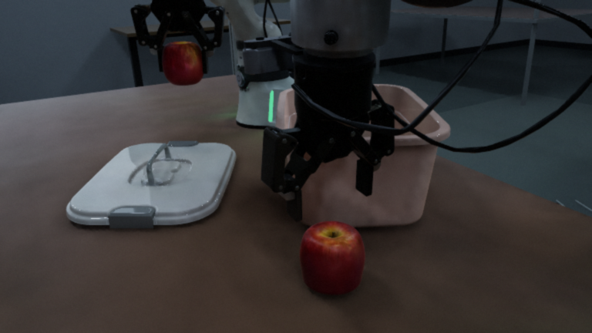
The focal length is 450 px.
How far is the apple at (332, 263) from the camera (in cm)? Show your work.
Real size ~ 8.3 cm
Opposite edges: (332, 221), (332, 295)
Size in the image = 295 - 221 = 74 px
Depth = focal length * real size / size in the image = 450 * 8.3 / 74 = 50.5 cm
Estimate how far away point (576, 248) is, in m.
0.58
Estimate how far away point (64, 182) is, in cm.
84.5
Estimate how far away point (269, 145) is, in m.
0.42
